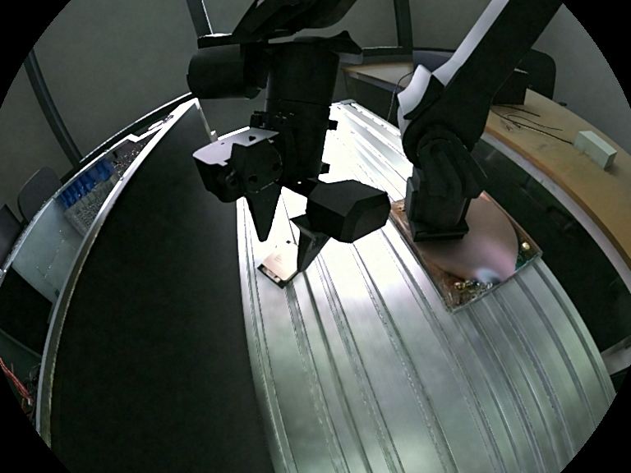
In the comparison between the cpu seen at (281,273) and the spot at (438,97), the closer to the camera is the spot at (438,97).
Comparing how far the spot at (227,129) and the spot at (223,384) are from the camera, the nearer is the spot at (223,384).
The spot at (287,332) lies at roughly 8.2 in from the camera.
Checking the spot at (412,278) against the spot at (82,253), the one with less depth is the spot at (82,253).
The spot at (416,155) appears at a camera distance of 6.7 in.
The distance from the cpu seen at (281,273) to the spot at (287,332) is 2.6 in.
